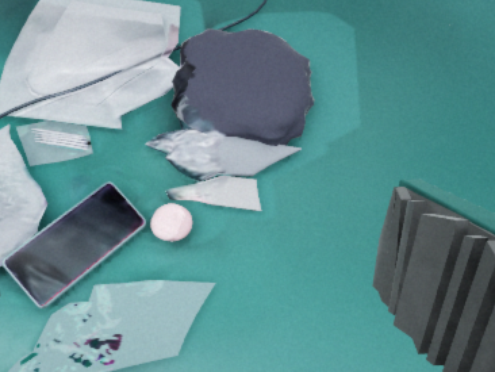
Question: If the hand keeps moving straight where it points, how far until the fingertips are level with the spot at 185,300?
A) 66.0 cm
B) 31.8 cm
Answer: B

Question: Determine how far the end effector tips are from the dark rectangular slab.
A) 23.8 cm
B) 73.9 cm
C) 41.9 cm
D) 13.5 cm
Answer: C

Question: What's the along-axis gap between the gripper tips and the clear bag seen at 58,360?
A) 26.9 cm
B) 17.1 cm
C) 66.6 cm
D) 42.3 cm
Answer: A

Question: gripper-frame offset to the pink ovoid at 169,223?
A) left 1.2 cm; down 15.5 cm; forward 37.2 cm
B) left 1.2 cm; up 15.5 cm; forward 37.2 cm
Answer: A

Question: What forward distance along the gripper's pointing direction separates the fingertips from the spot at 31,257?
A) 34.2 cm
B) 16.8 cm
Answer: A

